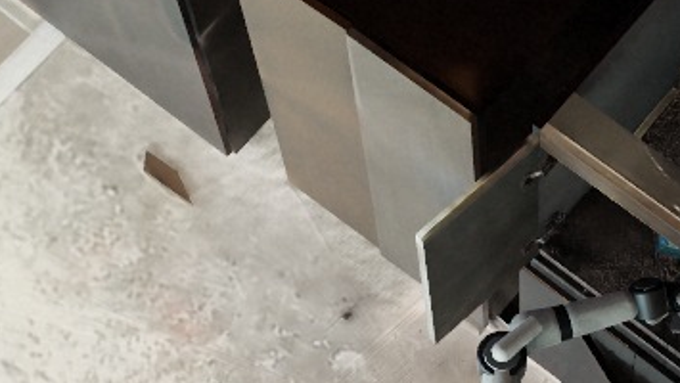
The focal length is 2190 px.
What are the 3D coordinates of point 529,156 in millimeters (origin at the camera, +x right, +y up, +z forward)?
(321, 60, 3696)

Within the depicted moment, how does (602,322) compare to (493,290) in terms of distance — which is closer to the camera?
(602,322)

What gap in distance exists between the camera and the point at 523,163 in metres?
3.705

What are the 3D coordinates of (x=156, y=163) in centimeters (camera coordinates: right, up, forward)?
(-42.2, 6.4, 502.0)

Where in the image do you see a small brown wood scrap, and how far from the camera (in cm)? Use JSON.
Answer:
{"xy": [156, 167], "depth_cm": 501.6}

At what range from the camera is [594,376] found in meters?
4.269

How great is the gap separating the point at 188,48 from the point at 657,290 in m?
1.183

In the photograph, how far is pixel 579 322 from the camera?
12.542ft

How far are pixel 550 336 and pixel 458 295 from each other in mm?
249

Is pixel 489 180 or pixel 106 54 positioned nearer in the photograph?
pixel 489 180

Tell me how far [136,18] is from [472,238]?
1.103 metres

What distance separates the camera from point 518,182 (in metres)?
3.761

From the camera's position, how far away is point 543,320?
12.526ft

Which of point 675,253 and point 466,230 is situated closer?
point 466,230

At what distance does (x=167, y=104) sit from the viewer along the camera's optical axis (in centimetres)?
497.7

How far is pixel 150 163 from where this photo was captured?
5.021 m

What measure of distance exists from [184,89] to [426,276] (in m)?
1.152

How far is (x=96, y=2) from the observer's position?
470.4 centimetres
